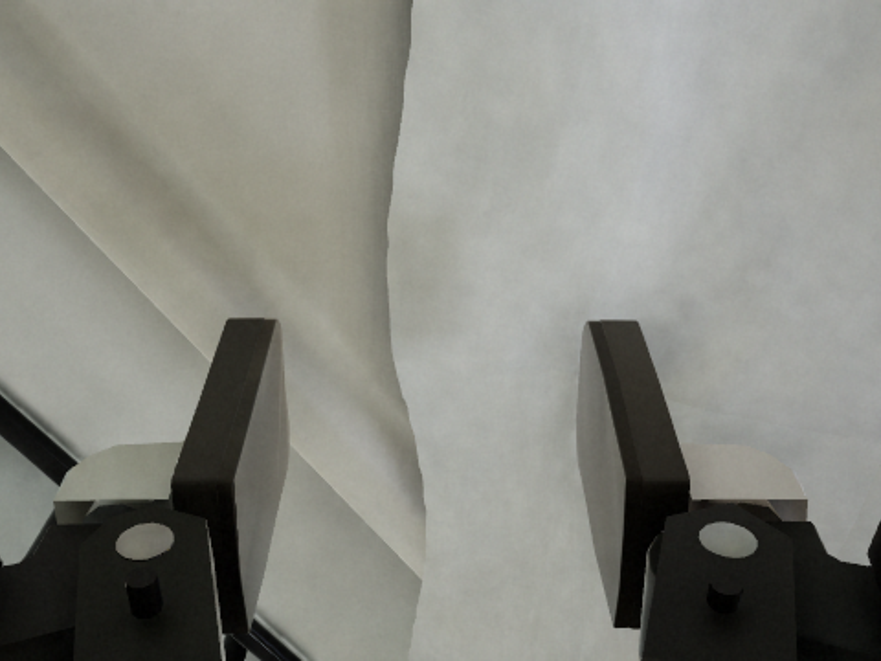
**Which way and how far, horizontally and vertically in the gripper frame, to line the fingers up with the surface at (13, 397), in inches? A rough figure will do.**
Left: 4 inches / down: 2 inches

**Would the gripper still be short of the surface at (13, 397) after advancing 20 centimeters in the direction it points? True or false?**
False

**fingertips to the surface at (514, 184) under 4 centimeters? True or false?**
True

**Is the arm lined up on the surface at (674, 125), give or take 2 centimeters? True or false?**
False

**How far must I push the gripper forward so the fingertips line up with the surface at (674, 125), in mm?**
24 millimeters

